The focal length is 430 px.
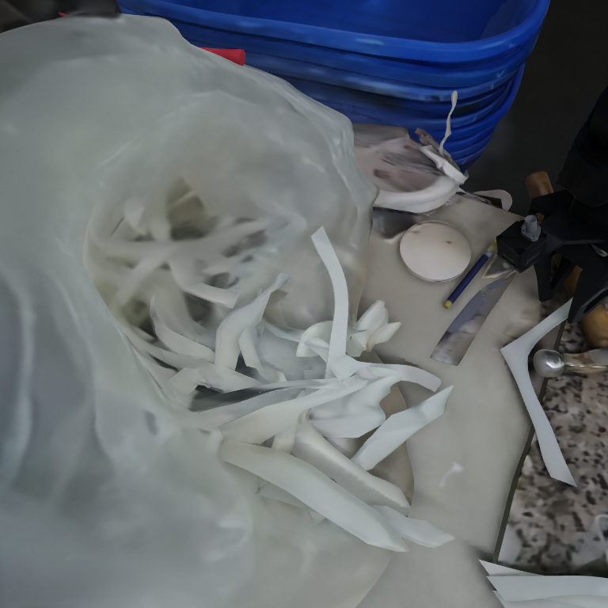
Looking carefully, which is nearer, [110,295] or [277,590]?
[277,590]

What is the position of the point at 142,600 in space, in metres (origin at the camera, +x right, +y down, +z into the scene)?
(-0.112, 0.207, 0.297)

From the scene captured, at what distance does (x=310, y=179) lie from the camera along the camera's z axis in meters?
0.394

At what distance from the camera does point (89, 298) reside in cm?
25.2

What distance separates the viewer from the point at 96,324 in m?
0.247

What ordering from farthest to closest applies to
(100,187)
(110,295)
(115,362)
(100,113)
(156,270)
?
(156,270) > (110,295) > (100,187) > (100,113) > (115,362)

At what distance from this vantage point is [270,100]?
0.366m

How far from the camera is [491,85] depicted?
54.1 cm

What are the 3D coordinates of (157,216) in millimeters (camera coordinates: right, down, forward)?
(-142, -85, 414)

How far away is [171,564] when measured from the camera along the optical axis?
0.967 feet

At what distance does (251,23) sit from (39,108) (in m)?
0.361

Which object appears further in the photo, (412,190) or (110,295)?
(412,190)

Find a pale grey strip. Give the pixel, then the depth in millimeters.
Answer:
(470, 314), 456 millimeters

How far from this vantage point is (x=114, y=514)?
27.9 cm

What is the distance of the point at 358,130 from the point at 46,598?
1.809 feet

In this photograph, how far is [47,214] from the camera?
263mm

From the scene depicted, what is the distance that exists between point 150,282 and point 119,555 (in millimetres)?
241

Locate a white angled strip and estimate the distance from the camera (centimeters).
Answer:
(548, 446), 37.8 centimeters

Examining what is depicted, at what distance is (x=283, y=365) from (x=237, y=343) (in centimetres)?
4.7

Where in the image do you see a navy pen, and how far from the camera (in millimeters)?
(457, 290), 461 millimeters
